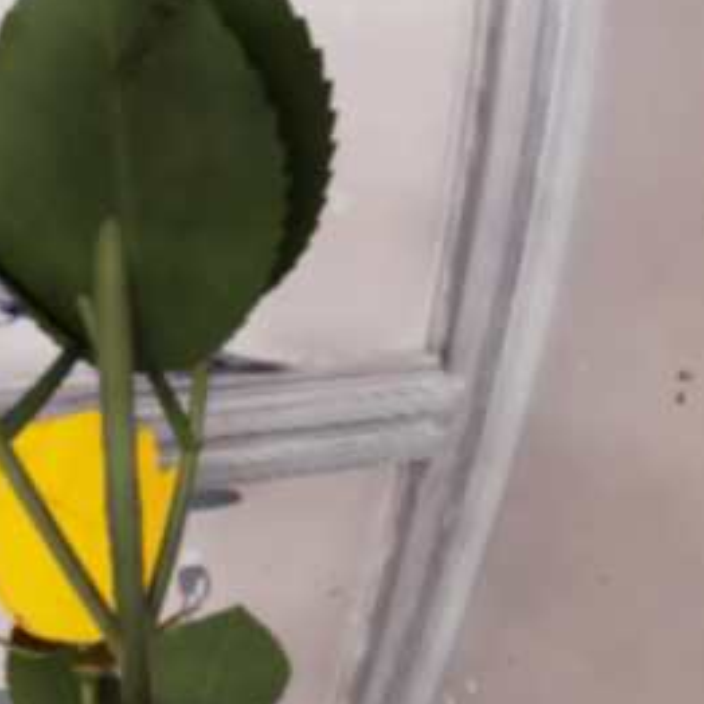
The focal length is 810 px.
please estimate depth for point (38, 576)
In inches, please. Point (38, 576) sits about 6.7in away.
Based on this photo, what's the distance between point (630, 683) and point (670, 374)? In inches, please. My estimate is 4.4in.
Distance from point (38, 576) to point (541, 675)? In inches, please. Straight line: 9.2in.
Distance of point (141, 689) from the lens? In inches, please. Roughly 3.4in.
